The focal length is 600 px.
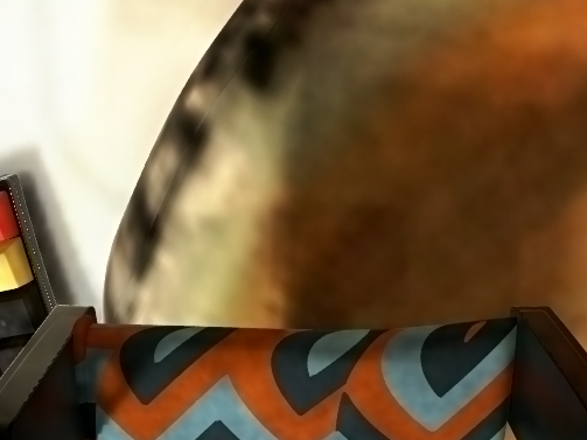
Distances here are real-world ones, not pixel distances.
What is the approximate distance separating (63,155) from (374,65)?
0.144 m

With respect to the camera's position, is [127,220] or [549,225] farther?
[127,220]

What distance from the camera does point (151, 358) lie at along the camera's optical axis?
0.306ft

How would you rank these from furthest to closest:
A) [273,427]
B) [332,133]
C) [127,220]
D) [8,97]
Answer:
[8,97]
[127,220]
[332,133]
[273,427]

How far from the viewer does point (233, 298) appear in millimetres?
164

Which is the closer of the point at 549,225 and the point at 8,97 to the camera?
the point at 549,225

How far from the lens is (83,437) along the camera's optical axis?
0.094m

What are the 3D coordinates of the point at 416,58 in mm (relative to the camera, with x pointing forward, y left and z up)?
(137, -29, 38)

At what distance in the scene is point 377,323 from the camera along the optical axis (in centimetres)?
16.0

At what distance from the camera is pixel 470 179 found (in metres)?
0.144

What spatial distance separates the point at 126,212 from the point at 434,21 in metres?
0.112

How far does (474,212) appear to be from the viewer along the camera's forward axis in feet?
0.481

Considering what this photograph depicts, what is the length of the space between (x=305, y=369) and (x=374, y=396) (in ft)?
0.041

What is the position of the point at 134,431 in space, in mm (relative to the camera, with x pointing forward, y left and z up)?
(95, 27, -36)

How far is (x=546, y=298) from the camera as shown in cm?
15.3

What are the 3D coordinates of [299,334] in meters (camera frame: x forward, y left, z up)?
(0.096, -0.001, -0.019)

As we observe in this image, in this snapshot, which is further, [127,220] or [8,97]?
[8,97]

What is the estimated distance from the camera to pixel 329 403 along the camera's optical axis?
0.308ft

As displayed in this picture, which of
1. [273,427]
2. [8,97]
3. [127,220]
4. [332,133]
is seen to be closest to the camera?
[273,427]

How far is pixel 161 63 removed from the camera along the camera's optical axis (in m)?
0.217

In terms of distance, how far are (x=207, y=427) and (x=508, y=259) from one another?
93mm

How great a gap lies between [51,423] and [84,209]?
0.542 feet
